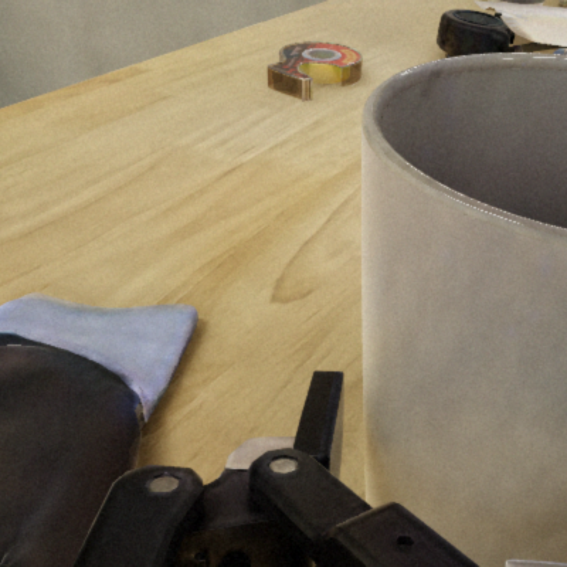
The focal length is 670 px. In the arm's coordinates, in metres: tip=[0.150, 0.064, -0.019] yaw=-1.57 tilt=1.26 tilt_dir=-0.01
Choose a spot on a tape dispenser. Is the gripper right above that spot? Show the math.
Tape dispenser: pixel (299, 60)
Going straight down, the gripper lands at: (489, 497)
Gap right in the image ~ -0.104 m
Gap up in the image ~ 0.371 m
Image right, in the arm's axes = (cos(yaw), sin(yaw)) = (cos(-1.57), sin(-1.57)) = (0.001, -1.000)
Image up, in the arm's axes = (-sin(yaw), cos(yaw)) = (1.000, 0.001)
Move = gap right * image right + gap up * image up = -0.104 * (0.001, -1.000) + 0.371 * (1.000, 0.001) = (0.371, 0.104) m
Target = tip + move = (0.150, 0.064) + (0.371, 0.104) = (0.521, 0.168) m
Length of the move = sqrt(0.371**2 + 0.104**2) = 0.385 m
Lined up (within 0.02 m)? 0.385 >= 0.02, so no
